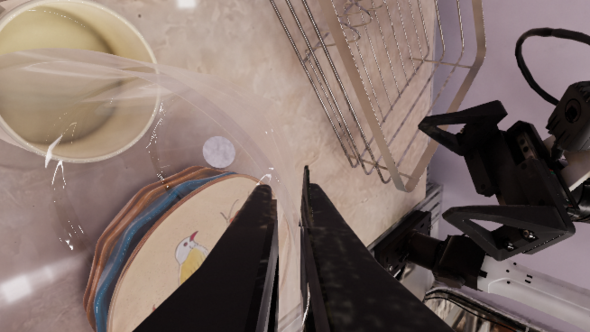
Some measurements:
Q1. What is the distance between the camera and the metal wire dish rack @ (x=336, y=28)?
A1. Approximately 0.302 meters

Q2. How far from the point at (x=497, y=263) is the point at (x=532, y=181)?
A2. Approximately 0.359 meters

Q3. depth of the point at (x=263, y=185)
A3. Approximately 0.078 meters

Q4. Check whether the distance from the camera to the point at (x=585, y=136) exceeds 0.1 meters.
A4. Yes

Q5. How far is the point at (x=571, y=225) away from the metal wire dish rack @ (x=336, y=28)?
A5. Approximately 0.240 meters

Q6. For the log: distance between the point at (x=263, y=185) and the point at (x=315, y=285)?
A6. Approximately 0.034 meters

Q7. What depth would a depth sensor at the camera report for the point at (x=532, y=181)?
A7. Approximately 0.304 meters

